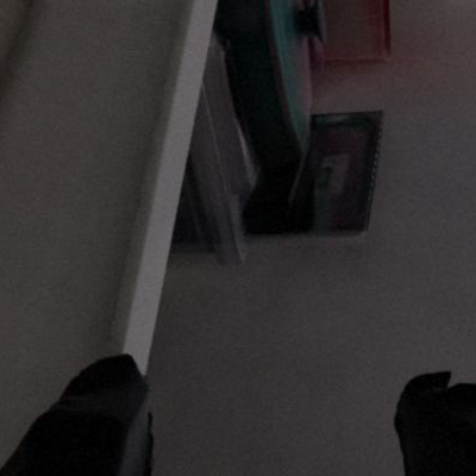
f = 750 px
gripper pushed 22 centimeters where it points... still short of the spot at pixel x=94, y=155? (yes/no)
No.
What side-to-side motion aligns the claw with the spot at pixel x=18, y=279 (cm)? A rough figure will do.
I need to move sideways to line up with the spot at pixel x=18, y=279, and the move is 5 centimeters to the left.
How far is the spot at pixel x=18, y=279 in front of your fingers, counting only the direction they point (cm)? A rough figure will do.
The forward distance from the fingertips along the approach axis to the spot at pixel x=18, y=279 is 7 centimeters.
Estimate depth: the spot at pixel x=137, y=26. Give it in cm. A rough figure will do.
Seen from the camera, the spot at pixel x=137, y=26 lies at a depth of 23 centimeters.
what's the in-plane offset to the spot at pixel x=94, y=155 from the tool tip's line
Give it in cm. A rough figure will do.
To aim the arm at the spot at pixel x=94, y=155, jog it 4 centimeters to the left and 1 centimeter up.
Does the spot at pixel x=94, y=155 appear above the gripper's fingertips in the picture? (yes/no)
Yes.
